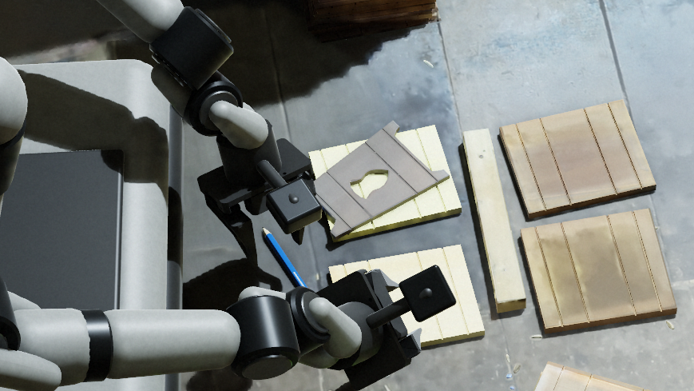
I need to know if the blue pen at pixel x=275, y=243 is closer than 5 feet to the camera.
No
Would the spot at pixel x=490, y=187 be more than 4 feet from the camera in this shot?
Yes
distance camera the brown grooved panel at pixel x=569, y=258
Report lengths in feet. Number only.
9.5
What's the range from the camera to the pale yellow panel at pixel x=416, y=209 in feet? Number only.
9.6
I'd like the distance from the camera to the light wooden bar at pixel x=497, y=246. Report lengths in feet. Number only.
9.5
